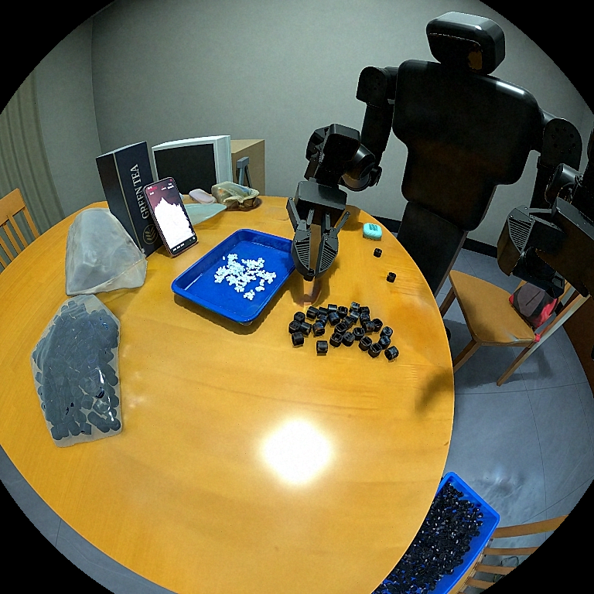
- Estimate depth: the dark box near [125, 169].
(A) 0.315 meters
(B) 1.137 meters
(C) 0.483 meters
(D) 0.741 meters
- (A)
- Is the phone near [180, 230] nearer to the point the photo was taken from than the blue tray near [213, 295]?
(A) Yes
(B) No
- (B)
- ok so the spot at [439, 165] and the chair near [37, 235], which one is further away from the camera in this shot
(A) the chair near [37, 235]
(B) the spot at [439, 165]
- (A)
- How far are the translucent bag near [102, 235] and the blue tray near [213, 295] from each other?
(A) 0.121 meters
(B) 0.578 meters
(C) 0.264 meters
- (C)
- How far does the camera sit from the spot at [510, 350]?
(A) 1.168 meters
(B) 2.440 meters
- (A)
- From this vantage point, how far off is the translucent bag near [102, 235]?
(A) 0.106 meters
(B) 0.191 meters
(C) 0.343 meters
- (C)
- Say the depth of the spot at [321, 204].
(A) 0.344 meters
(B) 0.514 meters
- (A)
